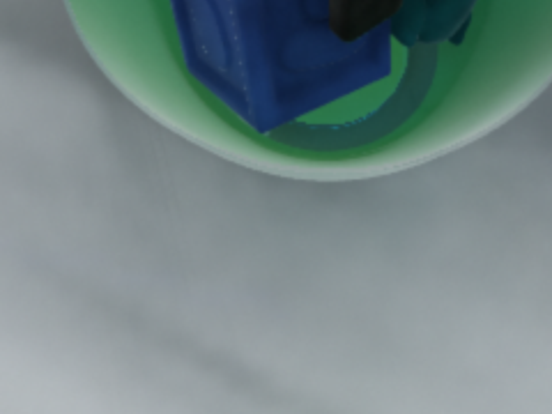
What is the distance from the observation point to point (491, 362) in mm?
220

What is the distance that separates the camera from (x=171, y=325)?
22.8 centimetres

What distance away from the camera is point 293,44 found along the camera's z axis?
0.612 feet

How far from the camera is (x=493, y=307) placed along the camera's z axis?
224mm

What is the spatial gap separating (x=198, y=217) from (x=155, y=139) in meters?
0.04

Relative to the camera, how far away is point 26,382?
0.23 m

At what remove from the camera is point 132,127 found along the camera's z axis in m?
0.25

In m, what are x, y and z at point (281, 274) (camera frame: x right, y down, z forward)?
(0.002, 0.024, 0.230)

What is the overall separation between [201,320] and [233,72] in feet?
0.29

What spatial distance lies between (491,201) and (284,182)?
7.7 centimetres

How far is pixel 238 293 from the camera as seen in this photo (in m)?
0.23

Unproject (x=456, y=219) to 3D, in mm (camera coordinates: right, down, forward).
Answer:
(66, 4, 232)

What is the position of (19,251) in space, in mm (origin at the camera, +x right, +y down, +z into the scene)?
(-92, 16, 237)

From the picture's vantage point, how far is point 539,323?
0.22 m

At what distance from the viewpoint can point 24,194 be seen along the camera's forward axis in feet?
0.80
